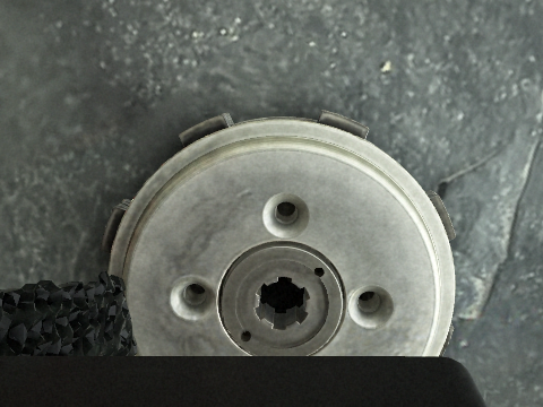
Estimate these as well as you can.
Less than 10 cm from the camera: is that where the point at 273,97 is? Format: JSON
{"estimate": false}

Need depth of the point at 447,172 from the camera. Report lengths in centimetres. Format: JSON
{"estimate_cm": 19.8}

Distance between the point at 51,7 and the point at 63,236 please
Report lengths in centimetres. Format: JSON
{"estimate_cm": 7.7}

